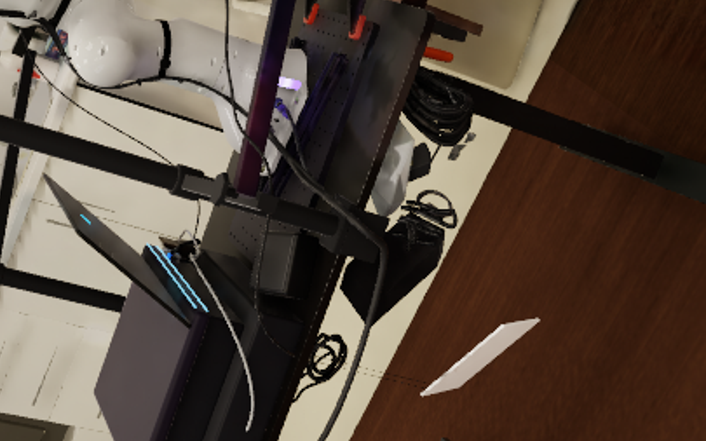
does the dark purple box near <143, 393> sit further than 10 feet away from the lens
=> no
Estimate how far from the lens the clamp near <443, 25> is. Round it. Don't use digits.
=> six feet
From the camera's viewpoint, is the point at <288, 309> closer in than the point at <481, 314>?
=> yes
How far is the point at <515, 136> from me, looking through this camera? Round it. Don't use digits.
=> nine feet
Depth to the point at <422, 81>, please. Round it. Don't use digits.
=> six feet
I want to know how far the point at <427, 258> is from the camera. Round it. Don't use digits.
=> six feet
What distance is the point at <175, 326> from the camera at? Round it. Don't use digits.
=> six feet
